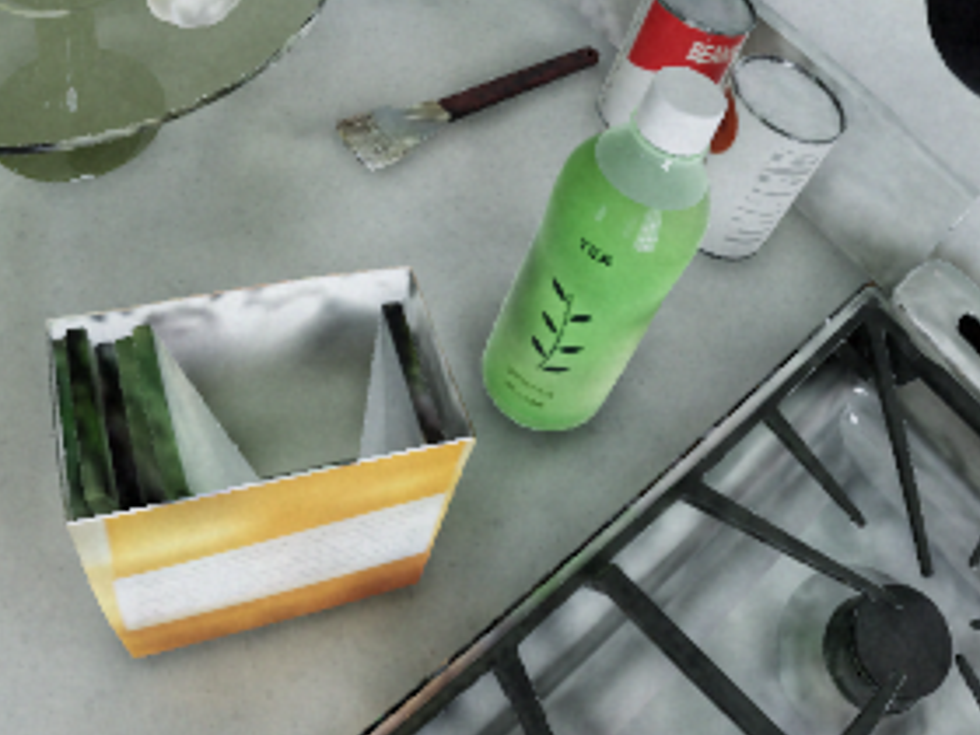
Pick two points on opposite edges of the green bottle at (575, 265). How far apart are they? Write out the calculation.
Actual size ≈ 6.3 cm
Edge pixels: (528, 243), (661, 306)
Size in pixels = √((661 − 528)² + (306 − 243)²) = 147 px
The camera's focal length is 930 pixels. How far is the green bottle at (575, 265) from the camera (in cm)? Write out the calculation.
Distance = focal length × actual size / size in pixels = 930 × 6.3 / 147 = 39.9 cm
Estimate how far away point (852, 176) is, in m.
0.60
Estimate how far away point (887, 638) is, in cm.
46.0
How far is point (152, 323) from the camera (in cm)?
29.3
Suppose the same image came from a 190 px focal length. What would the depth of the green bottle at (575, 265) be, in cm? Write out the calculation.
Distance = focal length × actual size / size in pixels = 190 × 6.3 / 147 = 8.1 cm
